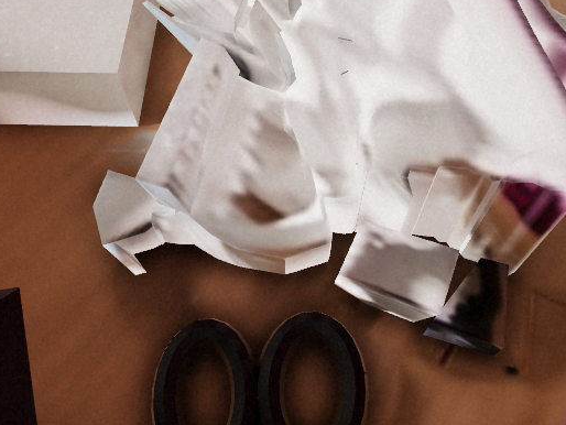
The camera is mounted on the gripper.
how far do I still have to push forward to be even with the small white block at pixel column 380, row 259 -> 3.0 inches
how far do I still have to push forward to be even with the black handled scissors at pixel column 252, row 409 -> 2.0 inches
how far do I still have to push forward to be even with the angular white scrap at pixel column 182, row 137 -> 3.5 inches
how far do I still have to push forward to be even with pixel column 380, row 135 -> 3.1 inches
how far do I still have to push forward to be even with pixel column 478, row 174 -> 2.8 inches
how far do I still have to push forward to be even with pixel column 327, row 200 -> 3.5 inches
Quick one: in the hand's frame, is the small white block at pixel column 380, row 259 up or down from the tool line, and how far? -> 0.6 inches down
